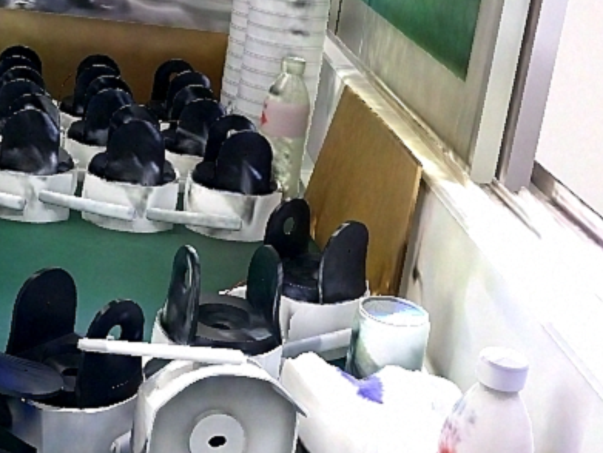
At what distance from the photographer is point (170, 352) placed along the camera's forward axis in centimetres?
81.3

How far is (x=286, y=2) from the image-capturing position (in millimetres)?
1566

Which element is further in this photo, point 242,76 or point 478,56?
point 242,76

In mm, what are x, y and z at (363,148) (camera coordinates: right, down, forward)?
(73, -93, 1377)

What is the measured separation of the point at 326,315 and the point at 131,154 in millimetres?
380

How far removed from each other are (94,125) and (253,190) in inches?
9.94

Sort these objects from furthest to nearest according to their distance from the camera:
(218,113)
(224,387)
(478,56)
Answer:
(218,113), (478,56), (224,387)

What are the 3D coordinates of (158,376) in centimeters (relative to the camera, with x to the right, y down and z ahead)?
(-10.5, 11.0, 84.0)

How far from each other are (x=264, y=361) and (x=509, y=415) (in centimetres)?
30.9

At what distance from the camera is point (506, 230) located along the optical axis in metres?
1.025

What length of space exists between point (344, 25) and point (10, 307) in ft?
2.667

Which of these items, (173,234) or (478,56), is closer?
(478,56)

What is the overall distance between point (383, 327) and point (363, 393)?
7.8 centimetres

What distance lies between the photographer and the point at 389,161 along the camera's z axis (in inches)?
49.80

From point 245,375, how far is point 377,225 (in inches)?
19.06

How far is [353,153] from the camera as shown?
1.407 m

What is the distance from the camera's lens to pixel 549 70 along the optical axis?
1.091 m

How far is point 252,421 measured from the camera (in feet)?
2.810

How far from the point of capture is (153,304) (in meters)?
1.211

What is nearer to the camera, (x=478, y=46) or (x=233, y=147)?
(x=478, y=46)

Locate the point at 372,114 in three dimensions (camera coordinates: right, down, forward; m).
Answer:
(0.084, -0.133, 1.375)

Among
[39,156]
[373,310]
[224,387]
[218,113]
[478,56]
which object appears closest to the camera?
[224,387]

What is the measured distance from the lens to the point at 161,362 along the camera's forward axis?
0.908 m
